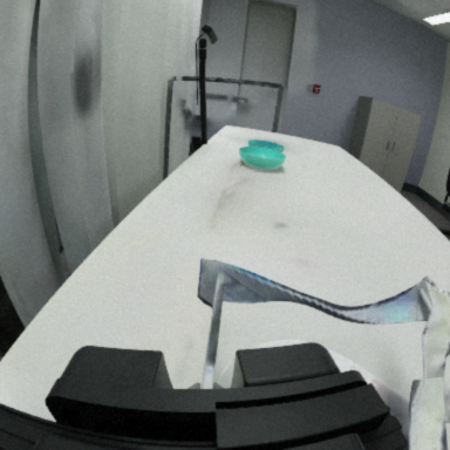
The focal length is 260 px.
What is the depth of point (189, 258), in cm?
34.7
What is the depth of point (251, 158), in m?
0.736
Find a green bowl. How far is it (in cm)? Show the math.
Location: (275, 161)
Edge pixels: (239, 154), (284, 161)
Size in the image = √((284 - 239)² + (161 - 154)²) = 46 px
Physical size ≈ 13.9 cm
Distance from the camera = focal length × physical size / size in the image = 260 × 13.9 / 46 = 78.6 cm
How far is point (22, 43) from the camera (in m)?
0.348
